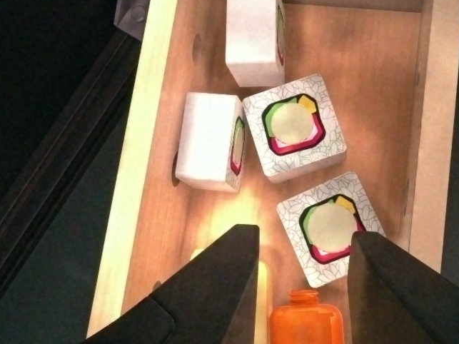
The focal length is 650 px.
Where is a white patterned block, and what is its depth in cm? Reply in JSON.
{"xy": [322, 226], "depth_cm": 26.4}
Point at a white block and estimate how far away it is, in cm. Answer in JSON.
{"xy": [210, 138], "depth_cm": 26.5}
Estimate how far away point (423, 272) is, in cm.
8.9
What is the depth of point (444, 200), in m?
0.214
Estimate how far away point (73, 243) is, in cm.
31.7
